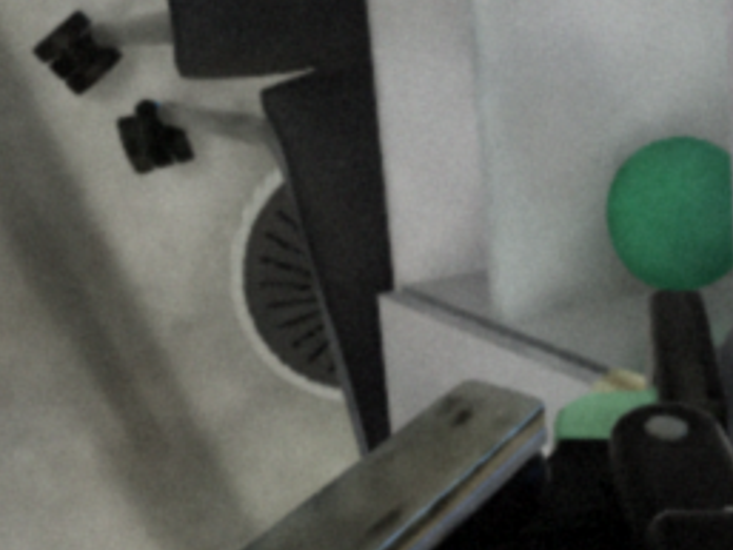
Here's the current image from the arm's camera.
distance camera point 92,266
Roughly is fine. Don't use digits. Answer: forty-two inches
Next, the distance between point 92,266 and point 395,323. Roughly is fine. Don't use digits. Answer: twenty-one inches
How big is the depth gap between point 192,448 and point 395,323? Roughly is fine. Don't use digits. Answer: twenty-one inches
